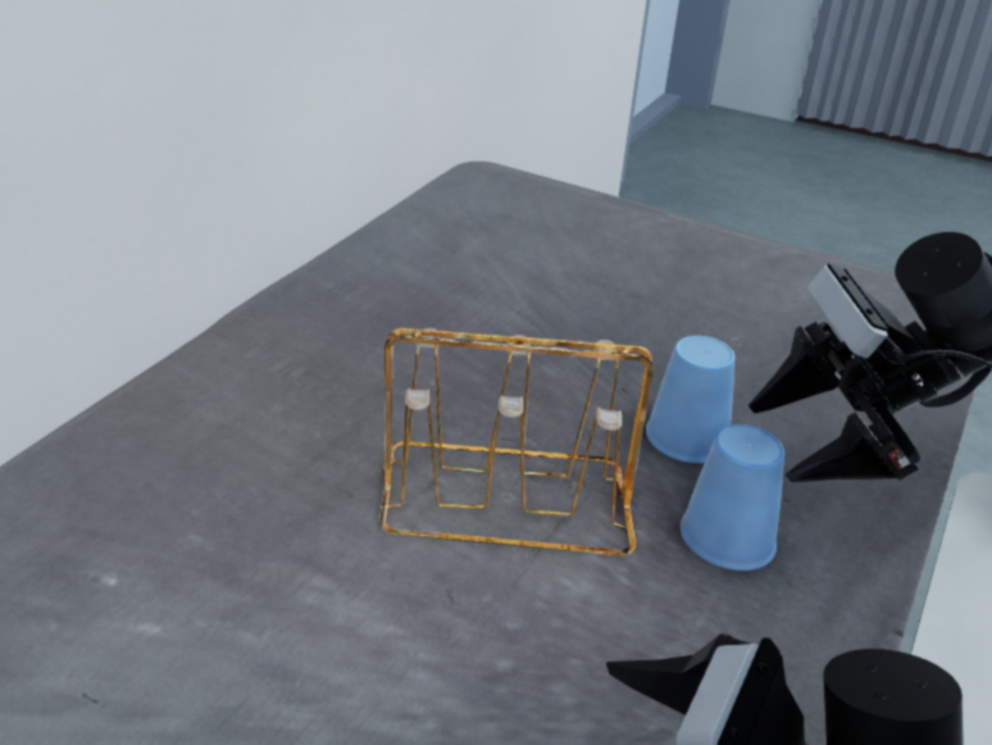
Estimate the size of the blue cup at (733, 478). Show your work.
Actual size ≈ 12.7 cm
Edges: (725, 569), (739, 424)
Size in pixels = √((739 − 725)² + (569 − 424)²) = 146 px
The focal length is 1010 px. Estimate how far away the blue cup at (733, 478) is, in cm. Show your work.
Distance from the camera = focal length × actual size ÷ size in pixels = 1010 × 12.7 ÷ 146 = 87.9 cm
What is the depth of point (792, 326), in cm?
122.1
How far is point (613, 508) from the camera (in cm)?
91.3
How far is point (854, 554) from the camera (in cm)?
90.0
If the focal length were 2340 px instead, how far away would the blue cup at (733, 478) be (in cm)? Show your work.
Distance from the camera = focal length × actual size ÷ size in pixels = 2340 × 12.7 ÷ 146 = 203.5 cm
